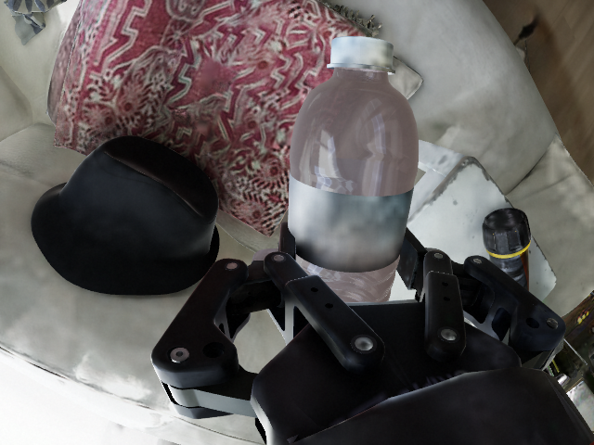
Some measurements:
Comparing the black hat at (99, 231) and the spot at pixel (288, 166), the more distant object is the spot at pixel (288, 166).
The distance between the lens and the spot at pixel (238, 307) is 11.6 cm.
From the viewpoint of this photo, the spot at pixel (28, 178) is 31.5 cm away.
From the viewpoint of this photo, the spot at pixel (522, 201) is 49.4 cm away.
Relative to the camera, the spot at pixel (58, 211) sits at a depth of 27.8 cm.
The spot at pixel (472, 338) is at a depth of 7.9 cm.
